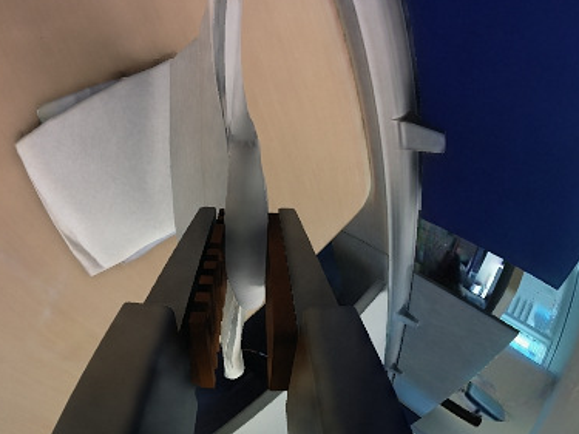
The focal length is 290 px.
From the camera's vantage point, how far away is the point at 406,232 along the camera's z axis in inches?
22.39

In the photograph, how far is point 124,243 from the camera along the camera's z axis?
23.0 cm

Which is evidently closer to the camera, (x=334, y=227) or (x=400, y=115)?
(x=400, y=115)

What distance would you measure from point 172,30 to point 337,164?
0.29 meters

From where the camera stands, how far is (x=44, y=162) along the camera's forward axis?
158 millimetres

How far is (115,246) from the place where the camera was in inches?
8.87

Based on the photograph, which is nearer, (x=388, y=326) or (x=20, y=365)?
(x=20, y=365)

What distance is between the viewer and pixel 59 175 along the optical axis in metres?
0.17

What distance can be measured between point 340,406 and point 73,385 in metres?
0.40

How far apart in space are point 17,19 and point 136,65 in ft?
0.38

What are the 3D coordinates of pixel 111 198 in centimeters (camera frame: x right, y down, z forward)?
(-14.8, -1.7, 20.6)

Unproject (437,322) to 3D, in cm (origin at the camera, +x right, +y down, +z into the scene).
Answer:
(41.3, 28.1, 67.8)

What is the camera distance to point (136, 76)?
181mm

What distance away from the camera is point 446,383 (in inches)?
33.57

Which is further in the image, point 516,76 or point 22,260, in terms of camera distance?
point 516,76

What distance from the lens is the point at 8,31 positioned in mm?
105

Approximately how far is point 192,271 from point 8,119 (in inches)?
9.23

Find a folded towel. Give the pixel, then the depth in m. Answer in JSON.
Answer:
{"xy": [198, 164], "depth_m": 0.141}
